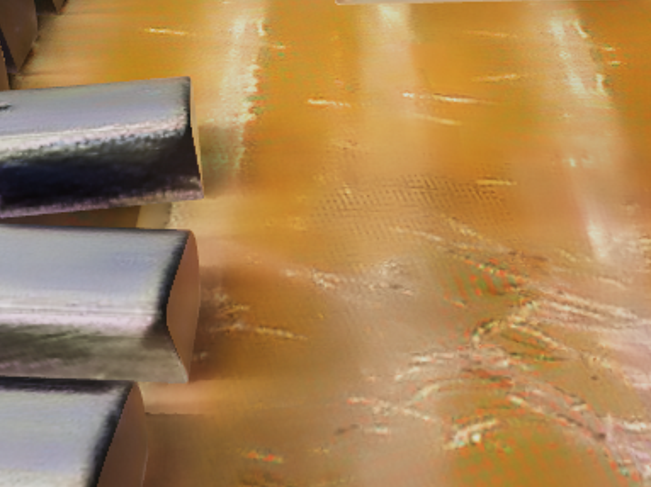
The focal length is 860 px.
Operator: Along the camera's depth axis, how much farther is the spot at <354, 117> than the spot at <395, 469>?
Robot: 9.3 cm
Operator: depth from camera for the spot at <400, 60>
Robot: 32.4 cm
Operator: Which is nearer to the camera, would you say: the spot at <167, 22> or the spot at <609, 133>?
Robot: The spot at <609, 133>
Operator: What is the distance between the camera and the spot at <33, 175>?
Robot: 25.5 cm
Operator: How far does the spot at <354, 117> sit from the spot at <33, 175>?
Robot: 10.9 cm
Operator: How far is the spot at <390, 87> from me, looking through this camera?
Robot: 31.3 cm
